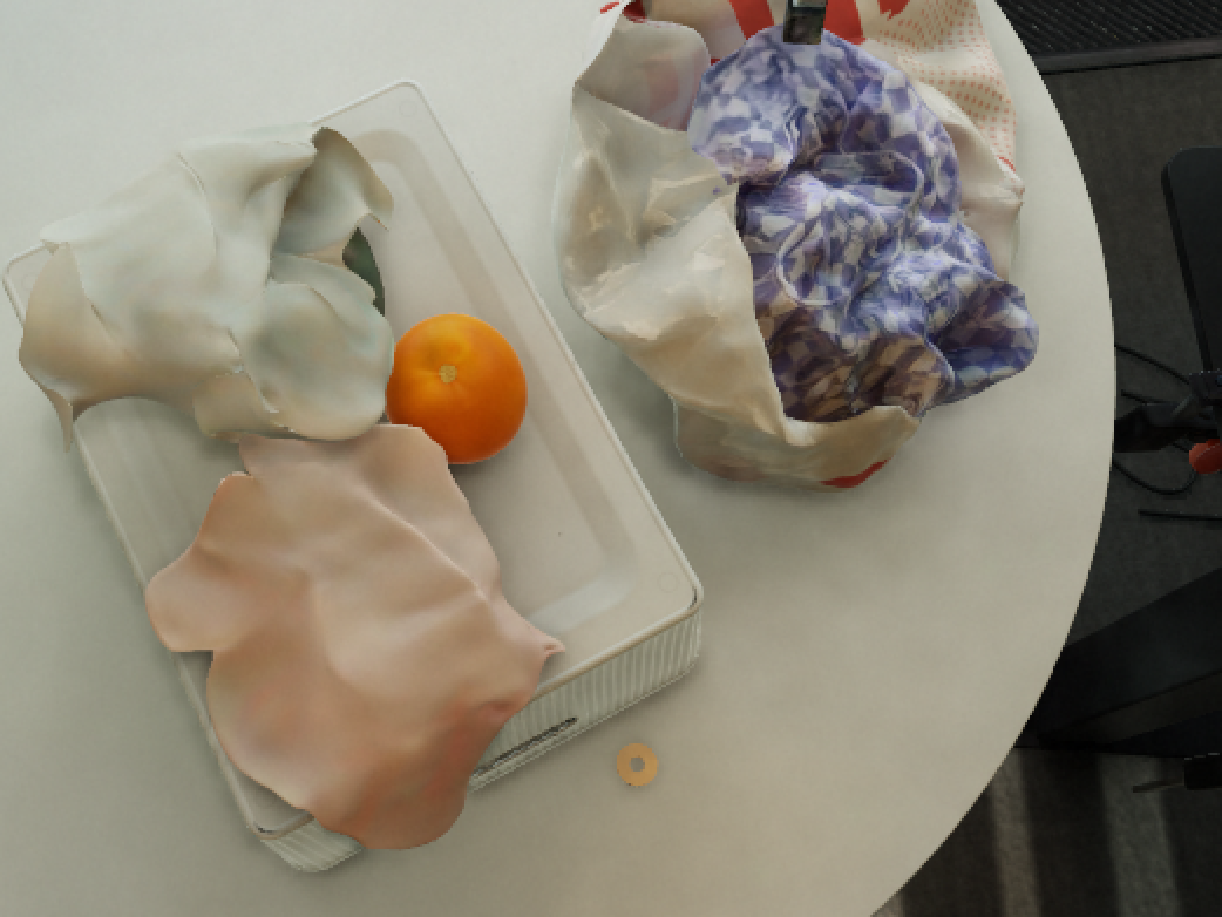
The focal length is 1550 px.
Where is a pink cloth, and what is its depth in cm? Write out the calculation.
Position in the image: (383, 599)
Endpoints: (203, 520), (511, 717)
Size in pixels = √((511 − 203)² + (717 − 520)²) = 366 px
True size ≈ 18.5 cm
Depth = focal length × true size ÷ size in pixels = 1550 × 18.5 ÷ 366 = 78.3 cm
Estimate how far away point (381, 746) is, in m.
0.76
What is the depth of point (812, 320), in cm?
89.9
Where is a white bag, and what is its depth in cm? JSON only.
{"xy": [662, 228], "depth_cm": 91.3}
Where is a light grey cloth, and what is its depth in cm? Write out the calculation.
Position in the image: (160, 268)
Endpoints: (31, 292), (363, 280)
Size in pixels = √((363 − 31)² + (292 − 280)²) = 332 px
True size ≈ 16.9 cm
Depth = focal length × true size ÷ size in pixels = 1550 × 16.9 ÷ 332 = 78.9 cm
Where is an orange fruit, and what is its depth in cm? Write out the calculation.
Position in the image: (446, 367)
Endpoints: (396, 344), (520, 428)
Size in pixels = √((520 − 396)² + (428 − 344)²) = 150 px
True size ≈ 7.8 cm
Depth = focal length × true size ÷ size in pixels = 1550 × 7.8 ÷ 150 = 80.6 cm
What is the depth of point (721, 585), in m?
0.97
